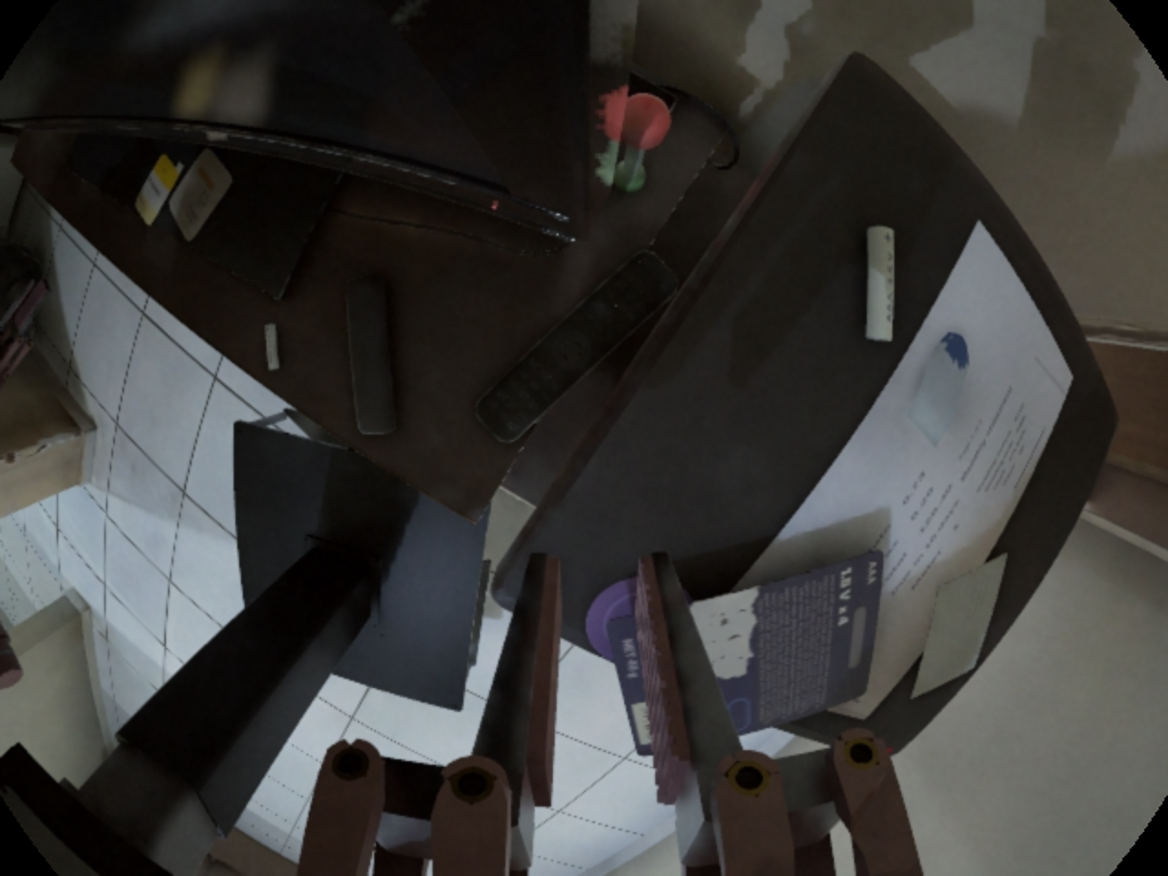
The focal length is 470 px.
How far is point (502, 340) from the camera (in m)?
0.382
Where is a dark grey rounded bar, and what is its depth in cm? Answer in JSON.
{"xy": [371, 322], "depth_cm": 36.0}
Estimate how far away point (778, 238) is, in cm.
14.9
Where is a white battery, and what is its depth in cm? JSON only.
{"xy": [878, 316], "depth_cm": 14.6}
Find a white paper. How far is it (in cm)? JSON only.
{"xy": [1011, 417], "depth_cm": 16.3}
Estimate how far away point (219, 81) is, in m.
0.131
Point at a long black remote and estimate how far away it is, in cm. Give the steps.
Pixel: (581, 338)
Endpoints: (487, 427), (664, 264)
Size in the image = √((664 − 487)² + (427 − 264)²) = 241 px
Physical size ≈ 19.3 cm
Distance = focal length × physical size ÷ size in the image = 470 × 19.3 ÷ 241 = 37.6 cm
